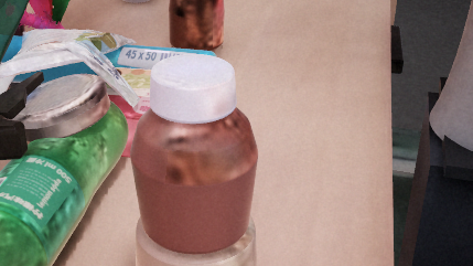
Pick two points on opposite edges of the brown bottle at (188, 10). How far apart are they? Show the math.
Physical size ≈ 6.1 cm
Endpoints: (168, 10), (224, 10)
Apparent size = 224 - 168 = 56 px
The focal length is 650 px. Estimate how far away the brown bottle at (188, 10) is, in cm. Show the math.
Distance from the camera = focal length * physical size / apparent size = 650 * 6.1 / 56 = 70.8 cm
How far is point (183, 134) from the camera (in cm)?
29.8
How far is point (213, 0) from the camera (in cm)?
69.1
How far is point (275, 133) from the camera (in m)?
0.555
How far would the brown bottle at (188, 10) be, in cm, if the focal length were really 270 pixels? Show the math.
Distance from the camera = focal length * physical size / apparent size = 270 * 6.1 / 56 = 29.4 cm
